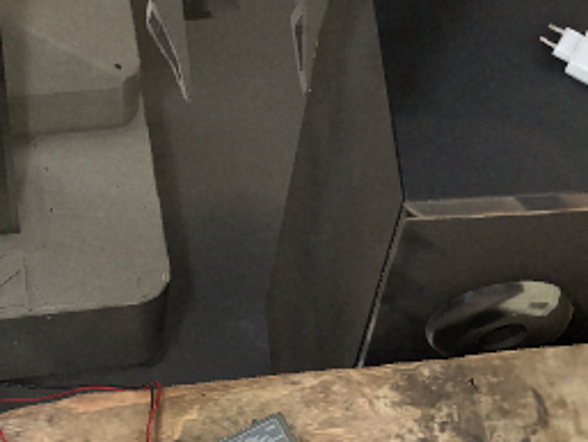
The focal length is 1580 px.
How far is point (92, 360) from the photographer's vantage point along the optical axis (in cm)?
223.0

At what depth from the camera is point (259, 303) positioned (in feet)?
7.90

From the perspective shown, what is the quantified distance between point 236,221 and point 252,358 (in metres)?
0.24

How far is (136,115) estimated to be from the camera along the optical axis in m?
2.25

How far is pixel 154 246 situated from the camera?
2.15 metres

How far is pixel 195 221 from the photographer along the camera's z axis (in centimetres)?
247.0

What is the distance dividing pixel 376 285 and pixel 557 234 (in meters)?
0.19

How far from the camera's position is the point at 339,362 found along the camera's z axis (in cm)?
177.5

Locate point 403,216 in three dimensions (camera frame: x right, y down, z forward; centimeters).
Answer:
(9.7, -0.4, 139.3)

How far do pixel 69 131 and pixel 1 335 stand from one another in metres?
0.30

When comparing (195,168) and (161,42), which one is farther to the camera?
(195,168)

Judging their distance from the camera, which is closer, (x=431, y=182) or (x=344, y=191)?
(x=431, y=182)

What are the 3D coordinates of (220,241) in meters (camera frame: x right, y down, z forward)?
(-0.113, 0.032, 2.456)

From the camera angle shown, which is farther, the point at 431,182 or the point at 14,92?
the point at 14,92

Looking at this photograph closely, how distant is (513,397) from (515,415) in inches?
0.74

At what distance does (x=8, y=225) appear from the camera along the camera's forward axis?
211.9 cm

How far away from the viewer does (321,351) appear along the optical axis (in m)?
1.90
